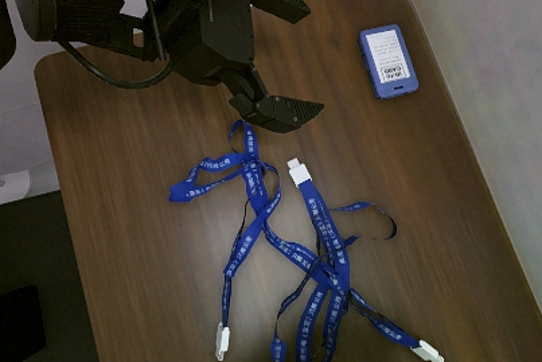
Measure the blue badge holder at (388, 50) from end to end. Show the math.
Actual size ≈ 10.8 cm
Opposite edges: (378, 28), (399, 92)
Apparent size = √((399 − 378)² + (92 − 28)²) = 67 px
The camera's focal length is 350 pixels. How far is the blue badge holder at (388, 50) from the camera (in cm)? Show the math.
Distance = focal length × actual size ÷ apparent size = 350 × 10.8 ÷ 67 = 56.4 cm
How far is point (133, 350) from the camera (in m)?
0.450
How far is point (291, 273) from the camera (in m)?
0.483
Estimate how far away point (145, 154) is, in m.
0.498
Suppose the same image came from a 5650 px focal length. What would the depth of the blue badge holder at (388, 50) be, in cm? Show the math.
Distance = focal length × actual size ÷ apparent size = 5650 × 10.8 ÷ 67 = 910.7 cm
